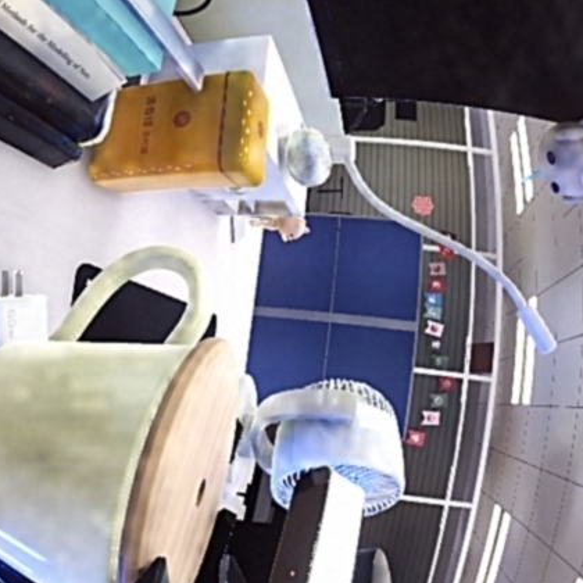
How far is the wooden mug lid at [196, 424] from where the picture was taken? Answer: Along the camera's viewing axis, the wooden mug lid at [196, 424] is 111 mm out.
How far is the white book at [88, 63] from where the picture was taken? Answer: Along the camera's viewing axis, the white book at [88, 63] is 215 mm out.
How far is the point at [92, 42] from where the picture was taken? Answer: Along the camera's viewing axis, the point at [92, 42] is 206 mm out.
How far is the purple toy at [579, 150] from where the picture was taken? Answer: Along the camera's viewing axis, the purple toy at [579, 150] is 294 mm out.
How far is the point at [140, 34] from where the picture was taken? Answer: Along the camera's viewing axis, the point at [140, 34] is 215 mm out.
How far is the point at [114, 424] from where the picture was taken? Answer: Along the camera's viewing axis, the point at [114, 424] is 94 mm out.
